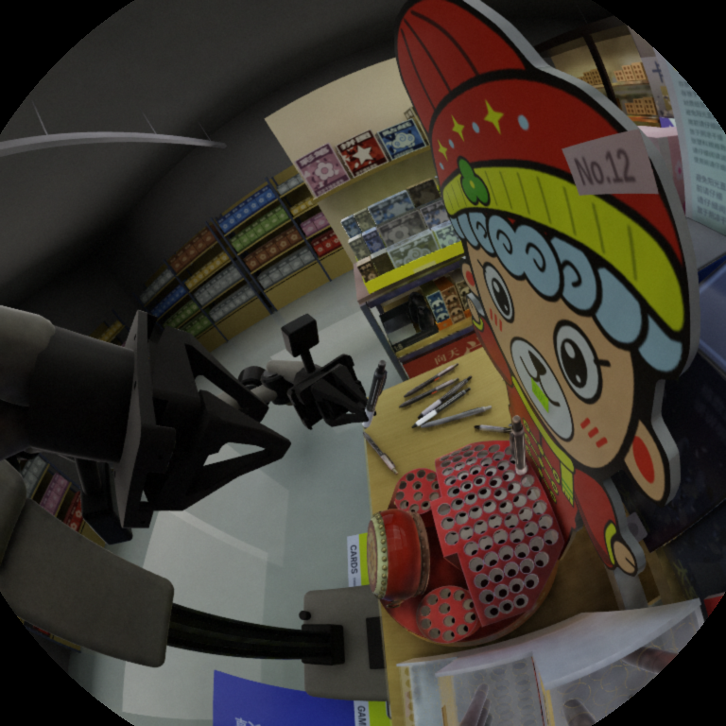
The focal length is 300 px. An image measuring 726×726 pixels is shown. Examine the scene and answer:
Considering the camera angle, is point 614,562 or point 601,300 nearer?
point 601,300

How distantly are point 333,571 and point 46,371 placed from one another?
1422 mm

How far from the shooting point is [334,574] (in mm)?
1107

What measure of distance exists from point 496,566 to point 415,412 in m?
0.413

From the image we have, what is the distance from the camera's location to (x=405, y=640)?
0.933 feet

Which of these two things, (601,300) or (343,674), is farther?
(343,674)

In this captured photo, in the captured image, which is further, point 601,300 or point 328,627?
point 328,627

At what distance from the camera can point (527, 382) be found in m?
0.178

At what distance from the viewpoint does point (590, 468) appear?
0.376 feet

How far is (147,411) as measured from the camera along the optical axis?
8.3cm

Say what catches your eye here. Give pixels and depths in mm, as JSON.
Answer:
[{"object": "white grip dark pen", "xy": [381, 379], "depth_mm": 266}, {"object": "cartoon display", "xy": [580, 312], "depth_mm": 82}]

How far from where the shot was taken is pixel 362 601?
0.806 meters

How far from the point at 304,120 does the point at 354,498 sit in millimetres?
1966

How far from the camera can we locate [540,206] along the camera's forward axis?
0.074 meters

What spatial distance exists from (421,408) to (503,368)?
388 millimetres

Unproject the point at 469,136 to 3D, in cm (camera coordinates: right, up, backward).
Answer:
(4.1, 8.8, -8.6)

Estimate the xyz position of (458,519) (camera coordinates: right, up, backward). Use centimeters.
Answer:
(10.2, -16.7, -27.4)

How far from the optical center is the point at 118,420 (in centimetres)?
8.9
